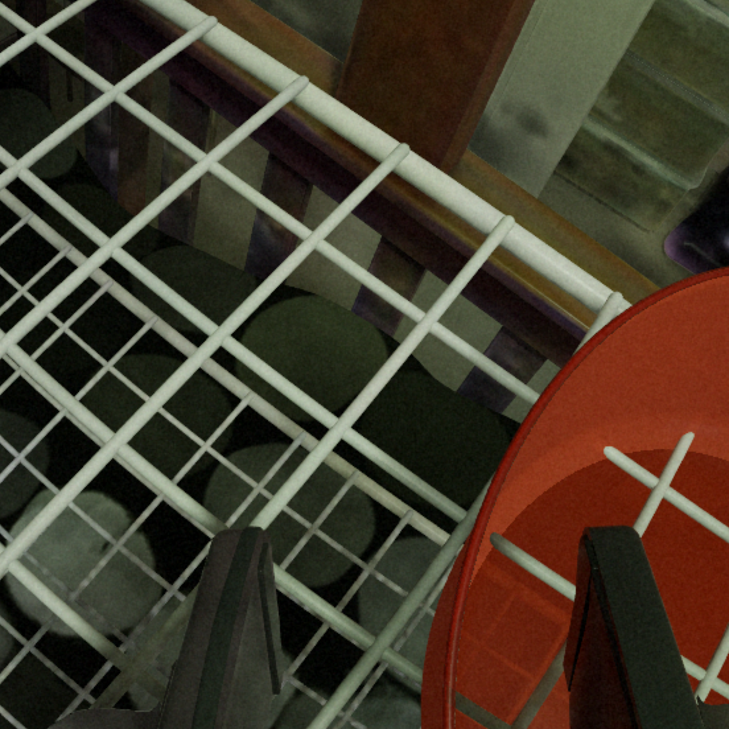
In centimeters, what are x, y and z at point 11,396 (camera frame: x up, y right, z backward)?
(-2.7, -23.5, -52.4)

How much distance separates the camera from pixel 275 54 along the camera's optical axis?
0.50 metres

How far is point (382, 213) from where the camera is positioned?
0.52m

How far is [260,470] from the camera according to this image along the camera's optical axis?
0.52 meters

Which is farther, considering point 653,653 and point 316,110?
point 316,110

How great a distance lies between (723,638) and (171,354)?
0.50 metres

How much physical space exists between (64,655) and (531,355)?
34.0 cm

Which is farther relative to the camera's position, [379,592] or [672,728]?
[379,592]

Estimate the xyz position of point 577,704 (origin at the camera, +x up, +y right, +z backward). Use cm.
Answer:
(-4.0, 2.4, -8.9)

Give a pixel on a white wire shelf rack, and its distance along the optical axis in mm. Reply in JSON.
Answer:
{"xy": [336, 464], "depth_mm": 338}

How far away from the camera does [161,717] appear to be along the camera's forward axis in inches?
2.82

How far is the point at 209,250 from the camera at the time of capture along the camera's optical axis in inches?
59.68

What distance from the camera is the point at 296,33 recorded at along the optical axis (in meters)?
0.51

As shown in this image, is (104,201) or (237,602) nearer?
(237,602)

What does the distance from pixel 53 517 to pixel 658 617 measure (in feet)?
0.30

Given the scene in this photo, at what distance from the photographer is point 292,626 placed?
465mm

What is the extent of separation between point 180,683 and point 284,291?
0.56 m

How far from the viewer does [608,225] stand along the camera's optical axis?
70.82 inches
